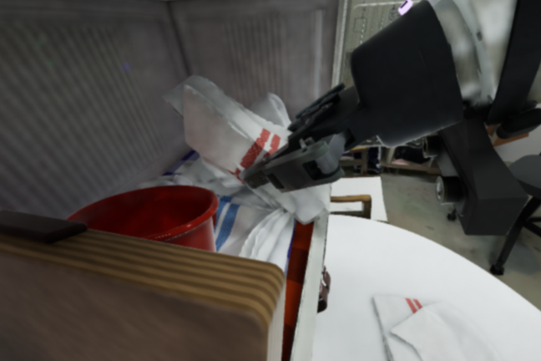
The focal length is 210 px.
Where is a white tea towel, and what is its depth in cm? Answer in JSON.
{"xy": [218, 124], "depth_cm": 17.7}
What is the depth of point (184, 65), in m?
0.384
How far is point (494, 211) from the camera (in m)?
0.123
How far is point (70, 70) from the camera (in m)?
0.230
